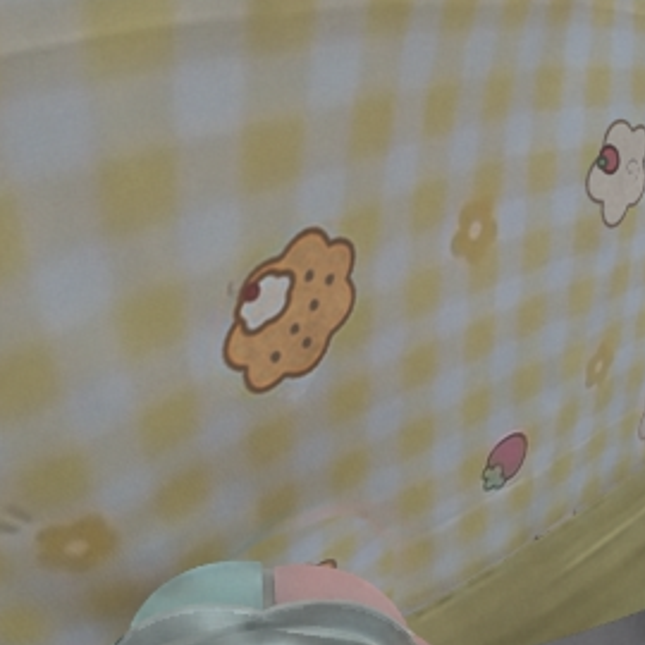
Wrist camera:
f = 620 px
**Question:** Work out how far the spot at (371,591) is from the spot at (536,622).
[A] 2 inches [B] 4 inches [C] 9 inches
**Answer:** [C]

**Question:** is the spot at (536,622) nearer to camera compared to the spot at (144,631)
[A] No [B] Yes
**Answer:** [A]

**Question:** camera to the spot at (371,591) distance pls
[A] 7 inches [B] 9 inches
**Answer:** [B]

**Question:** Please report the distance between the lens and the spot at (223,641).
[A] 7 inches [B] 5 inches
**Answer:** [A]

